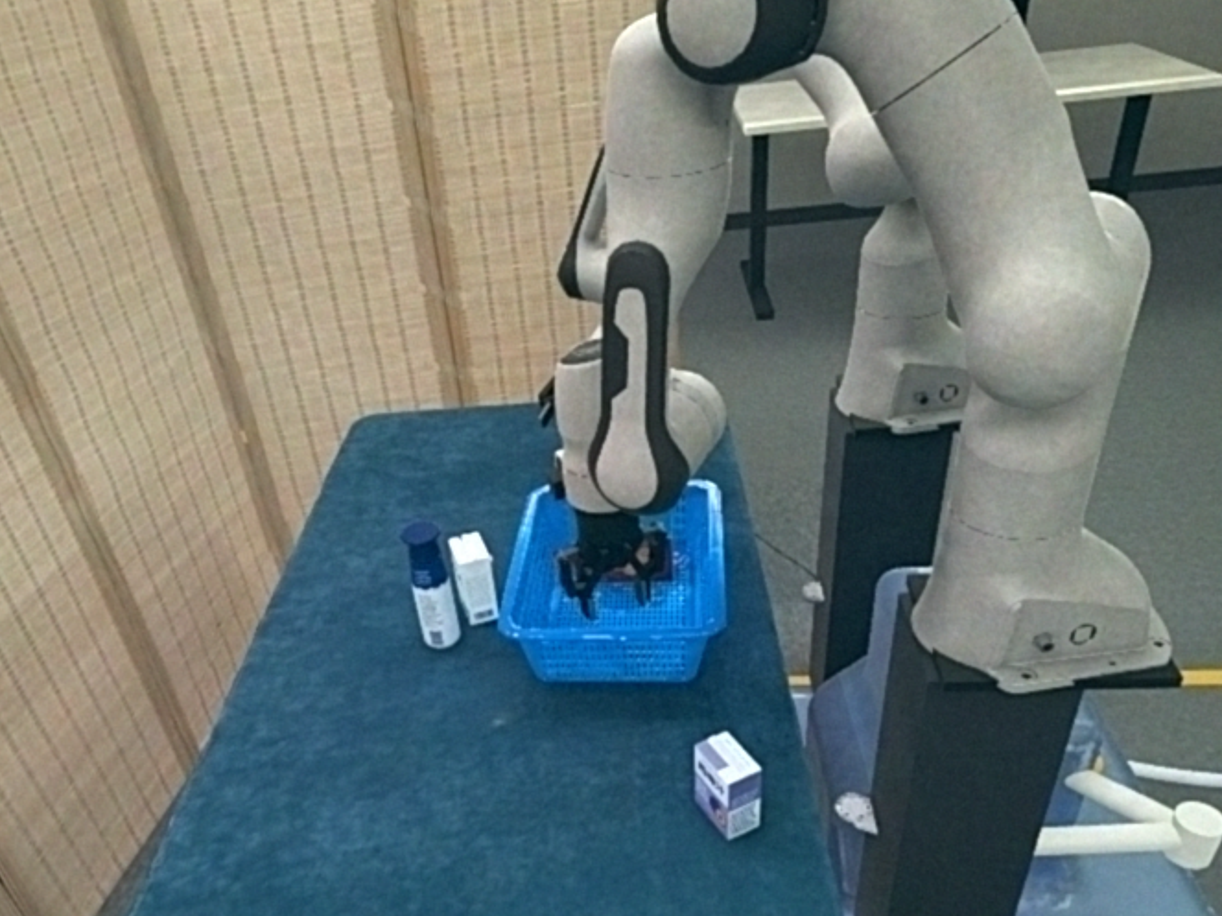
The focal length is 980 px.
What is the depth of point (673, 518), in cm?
138.9
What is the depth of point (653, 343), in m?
0.864
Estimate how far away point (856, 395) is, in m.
1.317
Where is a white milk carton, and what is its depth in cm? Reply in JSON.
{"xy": [472, 599], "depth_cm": 131.2}
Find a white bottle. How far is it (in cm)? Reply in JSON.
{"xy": [441, 629], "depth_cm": 127.8}
